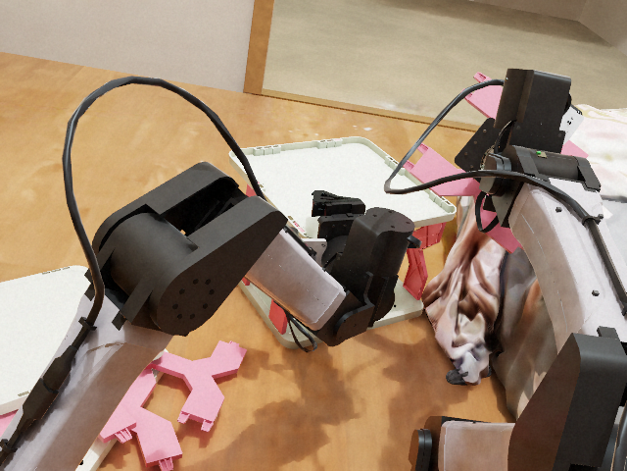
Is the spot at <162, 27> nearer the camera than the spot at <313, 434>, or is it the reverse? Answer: the spot at <313, 434>
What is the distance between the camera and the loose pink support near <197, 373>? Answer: 83.4 cm
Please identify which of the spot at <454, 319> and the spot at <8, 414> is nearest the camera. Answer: the spot at <8, 414>
